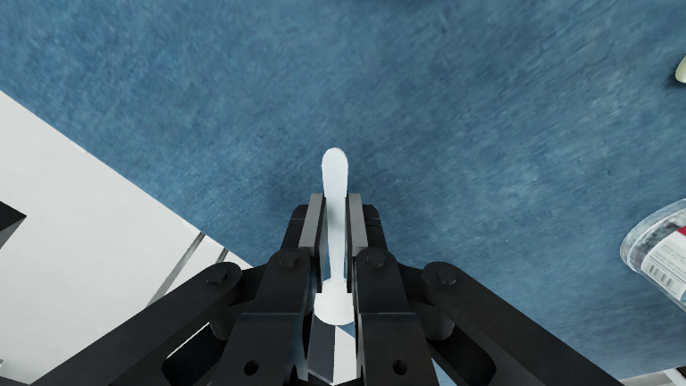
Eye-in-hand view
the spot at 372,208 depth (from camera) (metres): 0.105
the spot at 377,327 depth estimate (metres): 0.050
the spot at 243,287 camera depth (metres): 0.069
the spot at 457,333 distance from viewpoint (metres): 0.073
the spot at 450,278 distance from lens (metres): 0.065
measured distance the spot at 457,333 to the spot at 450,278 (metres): 0.022
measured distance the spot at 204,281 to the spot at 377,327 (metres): 0.046
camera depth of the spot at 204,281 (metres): 0.066
